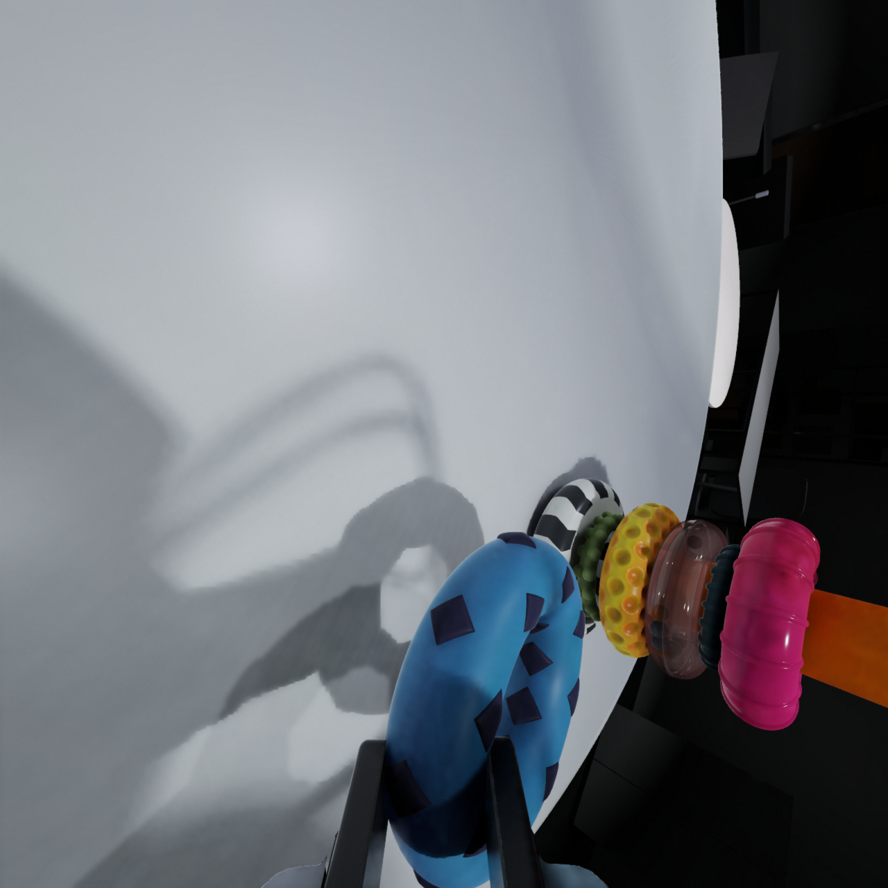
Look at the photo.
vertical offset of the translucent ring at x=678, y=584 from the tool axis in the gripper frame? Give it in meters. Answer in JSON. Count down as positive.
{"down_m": -0.009}
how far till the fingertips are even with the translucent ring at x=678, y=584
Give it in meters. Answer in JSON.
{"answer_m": 0.086}
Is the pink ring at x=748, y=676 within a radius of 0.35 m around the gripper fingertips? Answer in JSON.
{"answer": true}
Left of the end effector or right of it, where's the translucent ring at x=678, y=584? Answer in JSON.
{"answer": "right"}
